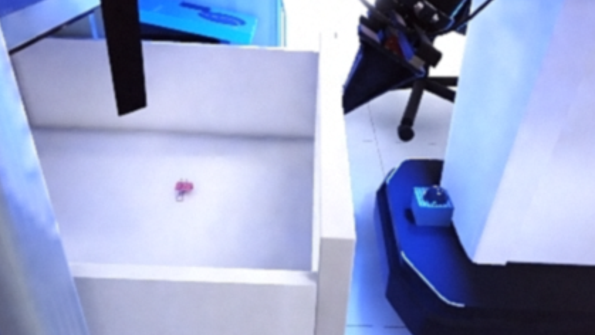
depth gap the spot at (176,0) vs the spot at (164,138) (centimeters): 73
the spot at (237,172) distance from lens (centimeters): 50
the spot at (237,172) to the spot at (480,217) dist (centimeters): 51
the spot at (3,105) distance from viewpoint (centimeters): 15
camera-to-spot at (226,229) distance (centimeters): 42
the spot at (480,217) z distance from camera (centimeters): 82
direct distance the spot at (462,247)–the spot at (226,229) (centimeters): 63
